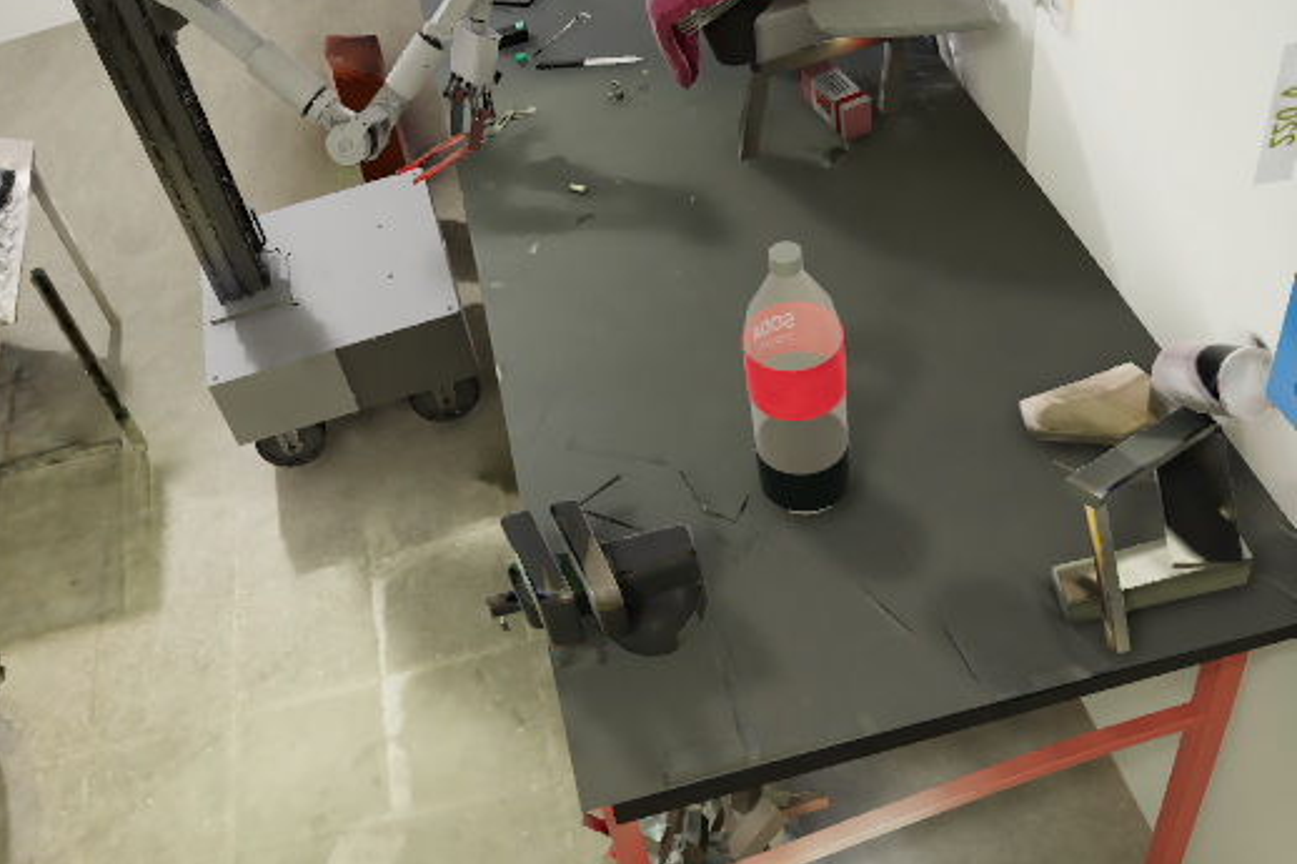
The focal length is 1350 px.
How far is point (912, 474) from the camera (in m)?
1.64
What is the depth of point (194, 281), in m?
3.79
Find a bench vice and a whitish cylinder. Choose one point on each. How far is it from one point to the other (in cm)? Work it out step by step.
Bench vice: pixel (657, 569), depth: about 151.4 cm
Whitish cylinder: pixel (1183, 379), depth: about 148.4 cm
Offset in the image plane: about 61.5 cm
Depth offset = 151.4 - 148.4 = 3.0 cm
Total distance = sqrt(offset in the image plane^2 + depth offset^2) = sqrt(61.5^2 + 3.0^2) = 61.6 cm
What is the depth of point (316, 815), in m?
2.53
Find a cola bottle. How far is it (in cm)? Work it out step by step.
Pixel: (784, 426)
Edges: (746, 380), (845, 373)
Apparent size = sqrt((845 - 746)^2 + (380 - 373)^2) = 99 px
Real size: about 10.8 cm
Distance = focal length * real size / apparent size = 1350 * 10.8 / 99 = 147.3 cm
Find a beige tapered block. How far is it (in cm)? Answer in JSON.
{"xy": [1090, 406], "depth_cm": 161.8}
